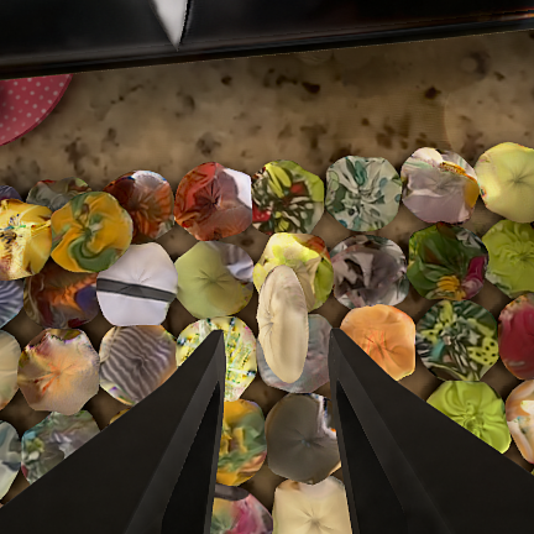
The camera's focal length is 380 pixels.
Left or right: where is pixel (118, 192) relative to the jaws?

left

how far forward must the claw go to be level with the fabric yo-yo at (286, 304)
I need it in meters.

~0.026 m

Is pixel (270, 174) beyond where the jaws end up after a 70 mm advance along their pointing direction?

yes

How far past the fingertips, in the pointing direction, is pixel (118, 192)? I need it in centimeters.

~8.1 cm

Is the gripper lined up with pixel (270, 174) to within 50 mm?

yes

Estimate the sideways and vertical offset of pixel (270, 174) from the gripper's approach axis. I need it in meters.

left 0.002 m, up 0.025 m

